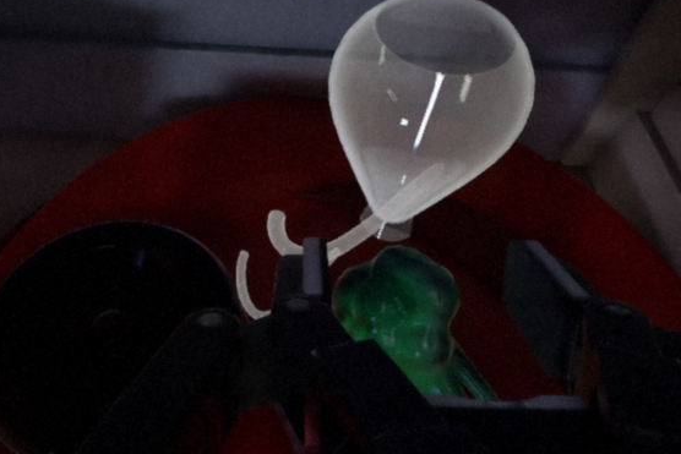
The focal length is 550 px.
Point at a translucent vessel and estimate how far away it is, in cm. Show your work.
Location: (408, 118)
Edges: (335, 127), (522, 128)
Size in pixels = sqrt((522 - 335)^2 + (128 - 127)^2) = 187 px
Actual size: about 5.4 cm
Distance = focal length * actual size / size in pixels = 550 * 5.4 / 187 = 15.9 cm
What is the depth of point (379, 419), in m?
0.079
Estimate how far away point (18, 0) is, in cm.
21.1
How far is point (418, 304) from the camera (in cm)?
14.9
